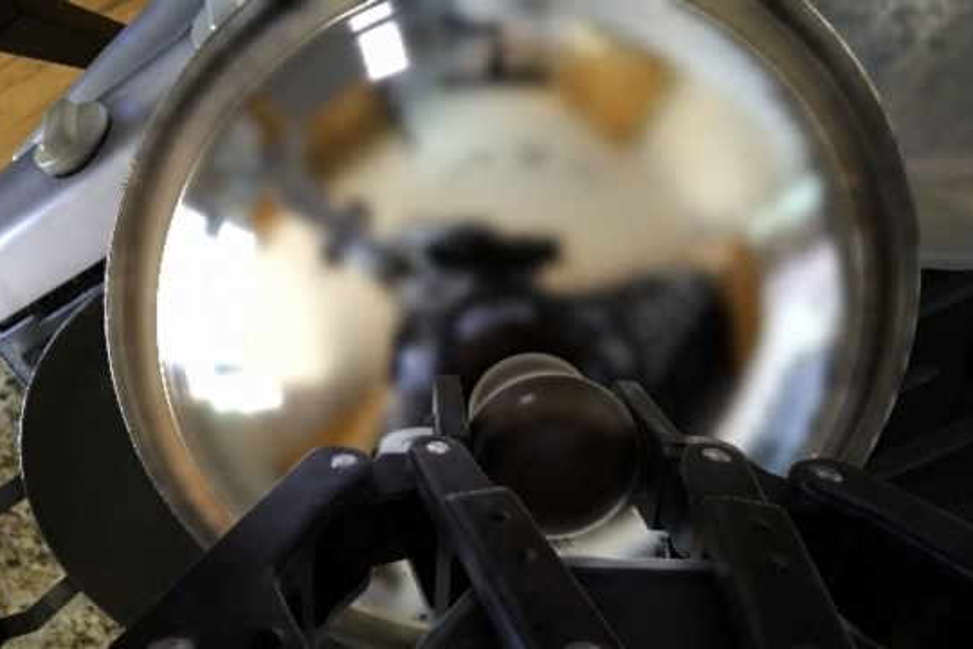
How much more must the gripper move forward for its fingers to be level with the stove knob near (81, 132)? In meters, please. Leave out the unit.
0.223
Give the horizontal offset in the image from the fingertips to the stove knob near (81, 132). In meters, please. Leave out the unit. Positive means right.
-0.231
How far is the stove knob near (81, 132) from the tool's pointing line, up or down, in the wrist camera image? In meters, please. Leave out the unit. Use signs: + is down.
-0.071
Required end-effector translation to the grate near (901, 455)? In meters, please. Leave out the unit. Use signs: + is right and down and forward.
0.291, 0.134, 0.210
